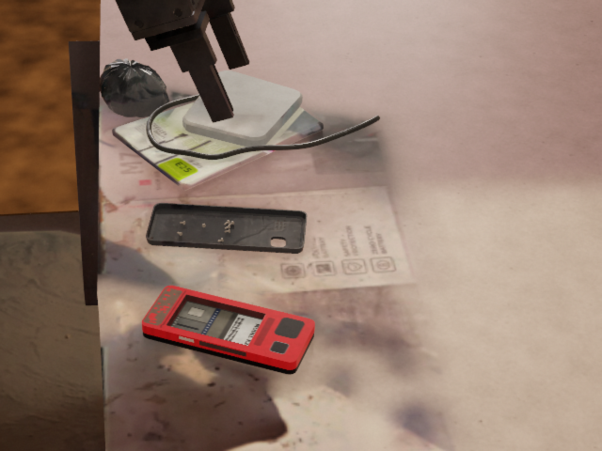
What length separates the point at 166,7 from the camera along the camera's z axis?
30.86 inches

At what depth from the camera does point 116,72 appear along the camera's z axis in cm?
109.3

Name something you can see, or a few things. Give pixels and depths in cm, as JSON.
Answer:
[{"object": "black phone back cover", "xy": [248, 232], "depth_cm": 96.7}, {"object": "black cable", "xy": [178, 102], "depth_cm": 109.8}]

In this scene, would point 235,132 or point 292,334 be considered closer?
point 292,334

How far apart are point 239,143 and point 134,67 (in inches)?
4.91

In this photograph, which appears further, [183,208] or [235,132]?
[235,132]

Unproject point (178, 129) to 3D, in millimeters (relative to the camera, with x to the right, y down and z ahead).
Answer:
(-105, -82, 1073)

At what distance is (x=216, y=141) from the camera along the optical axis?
1.059 metres

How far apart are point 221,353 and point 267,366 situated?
0.033 metres

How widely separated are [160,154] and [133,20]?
0.853ft

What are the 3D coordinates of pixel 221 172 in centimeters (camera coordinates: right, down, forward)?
(-6.5, -4.4, 102.9)

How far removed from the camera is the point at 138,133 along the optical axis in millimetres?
1066

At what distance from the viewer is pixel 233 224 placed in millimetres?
973

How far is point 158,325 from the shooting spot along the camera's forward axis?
2.828 feet

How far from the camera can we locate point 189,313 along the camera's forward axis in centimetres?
88.1

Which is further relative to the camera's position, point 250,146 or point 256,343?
point 250,146

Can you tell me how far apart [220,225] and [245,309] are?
4.52 inches

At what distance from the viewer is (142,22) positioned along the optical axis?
79.2 centimetres
